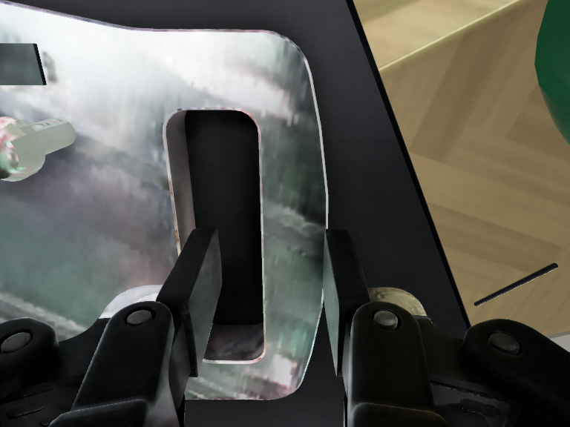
What distance separates the surface at 482,406 from the camera? In mm, please. Answer in JSON.
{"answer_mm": 60}

Could you figure out which of the surface at 229,403 and the surface at 87,234 is farther away? Answer in JSON.
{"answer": "surface at 229,403"}

Camera-to-surface at 223,199 range? In mm, please. Answer in JSON.
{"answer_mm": 128}

What depth would a depth sensor at the camera report for the surface at 296,301? In mm, please. Answer in JSON.
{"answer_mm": 120}

What's the distance from my viewpoint to the surface at 44,212? In mm, please. Answer in JSON.
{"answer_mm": 109}

